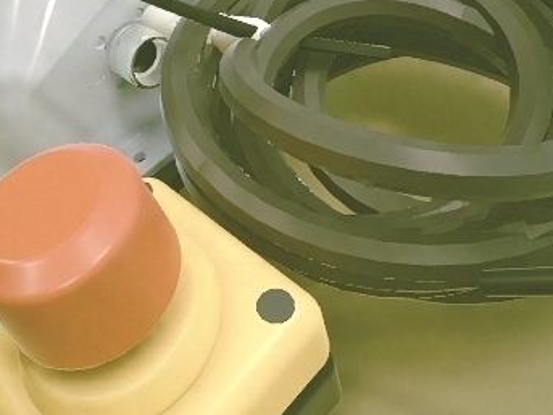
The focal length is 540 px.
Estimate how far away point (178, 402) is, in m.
0.116
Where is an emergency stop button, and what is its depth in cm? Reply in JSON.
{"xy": [54, 267], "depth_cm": 9.2}
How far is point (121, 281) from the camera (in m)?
0.098
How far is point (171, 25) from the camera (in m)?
0.205
